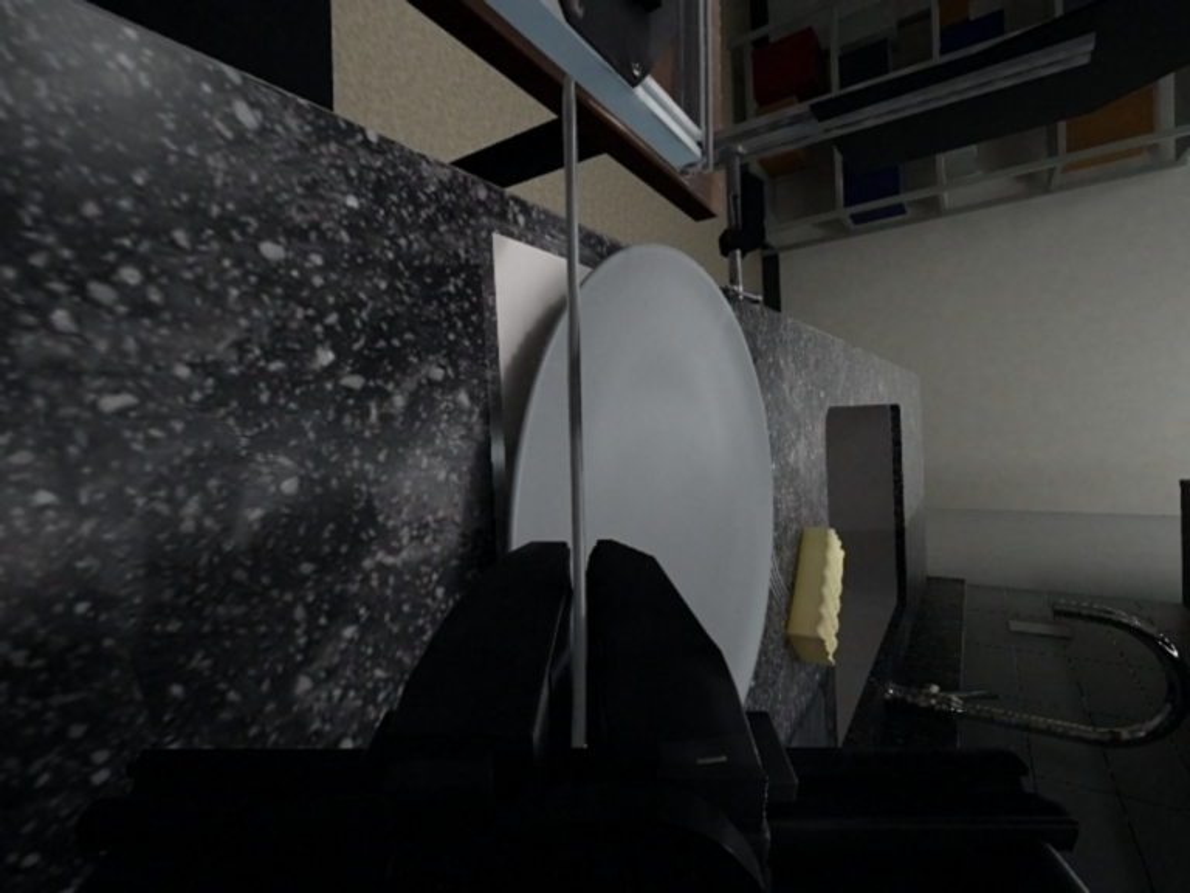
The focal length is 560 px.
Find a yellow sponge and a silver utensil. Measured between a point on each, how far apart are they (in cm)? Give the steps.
Yellow sponge: at (820, 603), depth ≈ 47.6 cm
Silver utensil: at (574, 427), depth ≈ 7.9 cm
Gap in the image plane ≈ 23.6 cm
Depth gap = 47.6 - 7.9 = 39.7 cm
Straight-line distance = √(gap in the image plane² + depth gap²) = √(23.6² + 39.7²) = 46.2 cm
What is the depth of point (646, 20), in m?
0.301
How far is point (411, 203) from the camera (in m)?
0.169
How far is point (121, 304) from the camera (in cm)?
11.1
